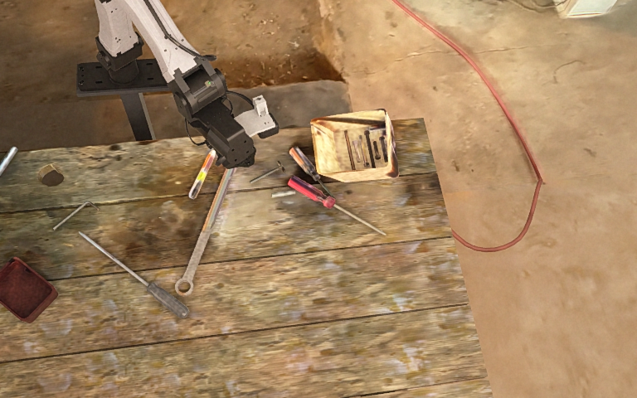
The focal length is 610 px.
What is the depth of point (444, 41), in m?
2.520
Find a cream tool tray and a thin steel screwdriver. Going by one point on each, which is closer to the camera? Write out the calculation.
Cream tool tray: at (371, 121), depth ≈ 136.3 cm
Thin steel screwdriver: at (173, 302), depth ≈ 115.3 cm
Comparison: 115.3 < 136.3
Closer to the camera: thin steel screwdriver
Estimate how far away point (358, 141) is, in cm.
135.9
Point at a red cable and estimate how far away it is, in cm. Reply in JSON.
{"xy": [516, 131], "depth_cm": 236.3}
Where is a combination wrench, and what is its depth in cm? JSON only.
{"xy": [216, 199], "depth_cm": 126.5}
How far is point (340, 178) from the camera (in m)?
1.292
